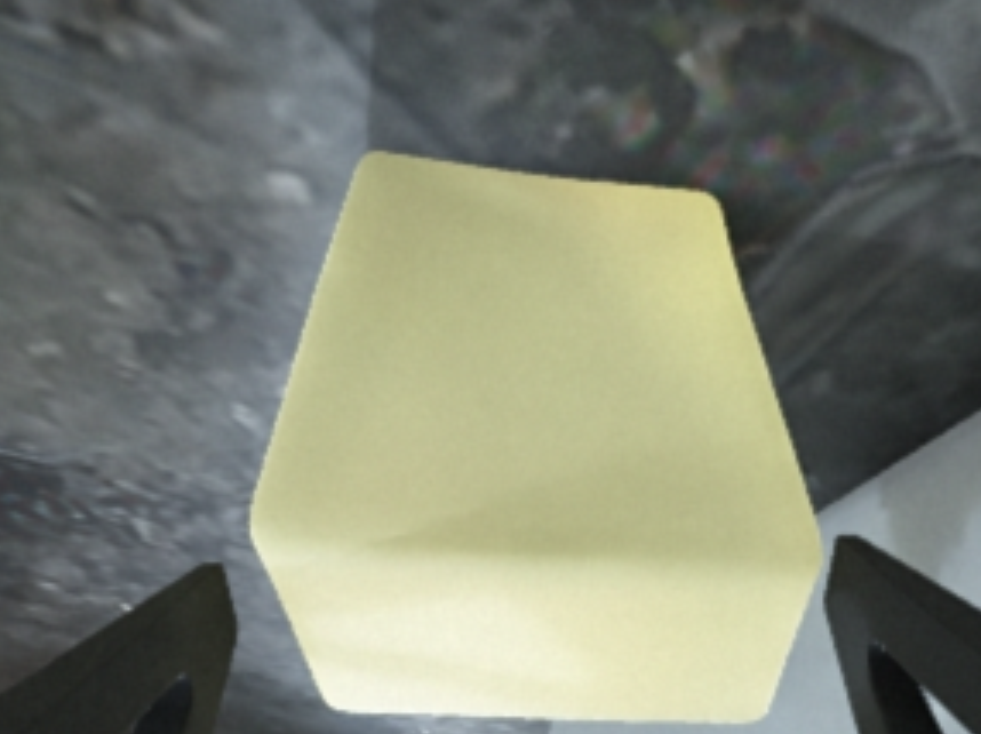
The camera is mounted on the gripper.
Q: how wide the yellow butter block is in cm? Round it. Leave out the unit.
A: 7
